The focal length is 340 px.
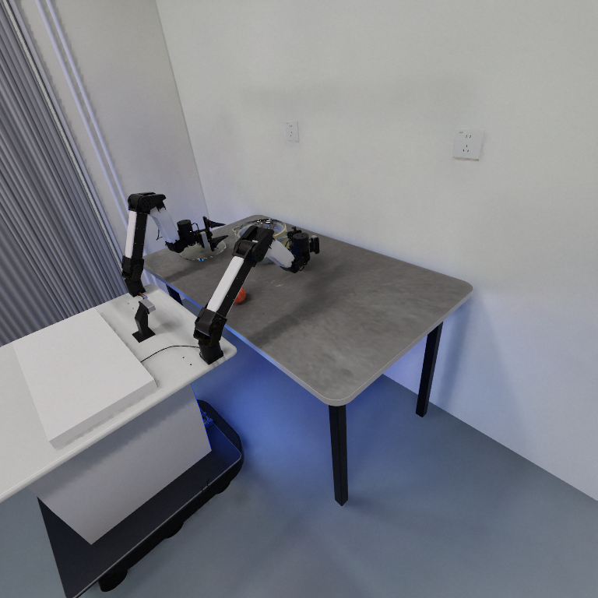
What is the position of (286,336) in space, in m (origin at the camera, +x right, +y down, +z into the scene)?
(-0.043, 0.126, 1.142)

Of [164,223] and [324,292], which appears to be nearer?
[324,292]

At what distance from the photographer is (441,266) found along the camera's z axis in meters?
1.370

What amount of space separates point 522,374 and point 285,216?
1.373 m

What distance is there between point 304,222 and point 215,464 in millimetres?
1251

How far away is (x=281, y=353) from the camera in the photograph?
1.078m

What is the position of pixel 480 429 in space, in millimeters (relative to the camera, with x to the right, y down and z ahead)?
(846, 610, 1602)

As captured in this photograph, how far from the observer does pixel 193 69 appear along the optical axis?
1988 mm

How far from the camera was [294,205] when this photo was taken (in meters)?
1.863

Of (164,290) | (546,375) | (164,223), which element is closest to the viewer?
(546,375)

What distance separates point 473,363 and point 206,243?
1.283 meters

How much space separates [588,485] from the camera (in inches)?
52.09

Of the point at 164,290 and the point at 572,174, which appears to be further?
the point at 164,290

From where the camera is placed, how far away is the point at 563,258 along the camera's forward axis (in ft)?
3.435

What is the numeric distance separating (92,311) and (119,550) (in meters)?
0.855

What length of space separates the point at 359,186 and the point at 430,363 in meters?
0.828

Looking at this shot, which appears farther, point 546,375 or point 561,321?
point 546,375

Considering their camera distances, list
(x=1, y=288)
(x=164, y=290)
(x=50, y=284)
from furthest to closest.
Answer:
(x=164, y=290) → (x=50, y=284) → (x=1, y=288)

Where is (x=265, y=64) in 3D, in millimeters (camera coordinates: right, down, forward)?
(-155, -1077, 1573)

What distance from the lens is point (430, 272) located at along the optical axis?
139.4cm

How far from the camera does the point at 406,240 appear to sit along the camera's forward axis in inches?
56.41

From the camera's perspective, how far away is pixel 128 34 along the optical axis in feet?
6.402

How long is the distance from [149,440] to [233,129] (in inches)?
65.22
